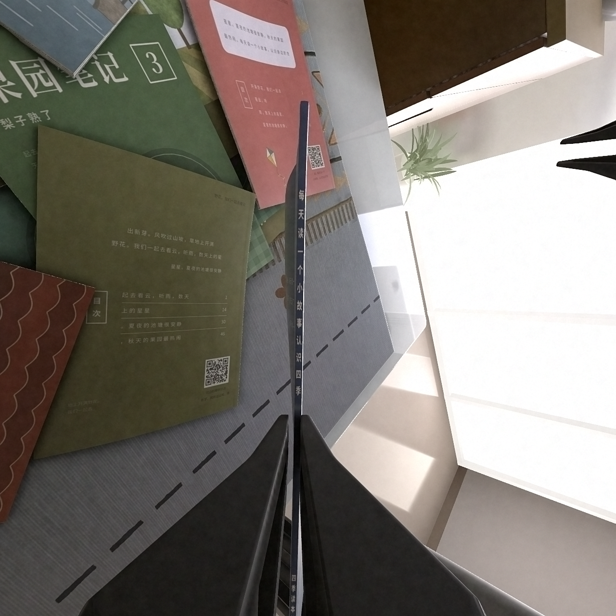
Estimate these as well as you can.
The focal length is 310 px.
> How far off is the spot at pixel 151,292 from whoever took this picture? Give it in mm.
253 mm
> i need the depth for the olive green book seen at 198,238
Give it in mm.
275 mm
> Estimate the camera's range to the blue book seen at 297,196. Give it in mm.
98 mm
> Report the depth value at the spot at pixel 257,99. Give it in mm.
326 mm
